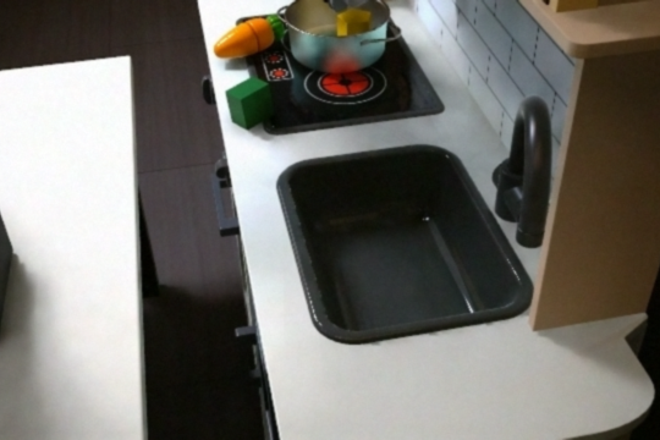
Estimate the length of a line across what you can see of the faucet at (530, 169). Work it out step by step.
Actual size ≈ 11.5 cm
Edge pixels: (530, 95), (530, 248)
Size in the image = 248 - 95 = 153 px
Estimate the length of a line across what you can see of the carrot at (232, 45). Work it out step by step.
Actual size ≈ 5.0 cm
Edge pixels: (215, 54), (254, 35)
Size in the image = √((254 - 215)² + (54 - 35)²) = 43 px
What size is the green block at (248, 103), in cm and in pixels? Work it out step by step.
Actual size ≈ 4.7 cm
Edge pixels: (229, 113), (270, 93)
Size in the image = √((270 - 229)² + (113 - 93)²) = 46 px
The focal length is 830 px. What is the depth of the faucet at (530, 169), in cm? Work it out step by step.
Depth = focal length · actual size / size in the image = 830 · 11.5 / 153 = 62.4 cm
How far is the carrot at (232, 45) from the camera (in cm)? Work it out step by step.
Depth = focal length · actual size / size in the image = 830 · 5.0 / 43 = 96.5 cm
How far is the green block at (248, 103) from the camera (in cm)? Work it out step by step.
Depth = focal length · actual size / size in the image = 830 · 4.7 / 46 = 84.8 cm
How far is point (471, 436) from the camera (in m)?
0.555
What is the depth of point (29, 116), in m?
1.115
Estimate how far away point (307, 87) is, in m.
0.915
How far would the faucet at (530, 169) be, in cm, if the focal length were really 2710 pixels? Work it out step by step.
Depth = focal length · actual size / size in the image = 2710 · 11.5 / 153 = 203.7 cm
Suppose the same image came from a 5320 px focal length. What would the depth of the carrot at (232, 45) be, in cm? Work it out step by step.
Depth = focal length · actual size / size in the image = 5320 · 5.0 / 43 = 618.6 cm
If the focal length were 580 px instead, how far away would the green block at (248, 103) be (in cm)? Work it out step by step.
Depth = focal length · actual size / size in the image = 580 · 4.7 / 46 = 59.3 cm
